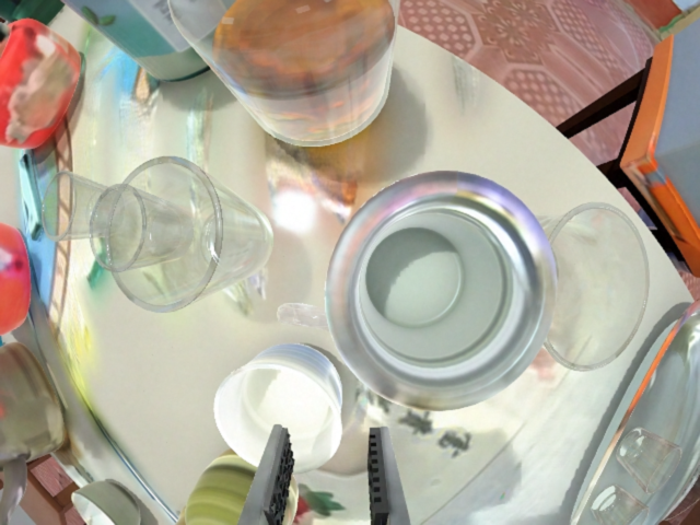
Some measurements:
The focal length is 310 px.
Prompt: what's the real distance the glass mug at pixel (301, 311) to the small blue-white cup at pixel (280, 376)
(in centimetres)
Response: 8.9 cm.

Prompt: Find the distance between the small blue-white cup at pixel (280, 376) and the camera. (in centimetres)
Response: 18.0 cm.

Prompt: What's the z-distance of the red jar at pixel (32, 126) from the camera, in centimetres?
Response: 15.8 cm.

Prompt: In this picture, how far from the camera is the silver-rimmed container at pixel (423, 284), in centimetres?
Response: 15.6 cm.

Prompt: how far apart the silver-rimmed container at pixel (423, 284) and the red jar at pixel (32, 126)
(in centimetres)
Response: 36.6 cm.

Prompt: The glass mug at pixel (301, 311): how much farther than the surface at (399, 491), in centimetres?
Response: 3.7 cm.

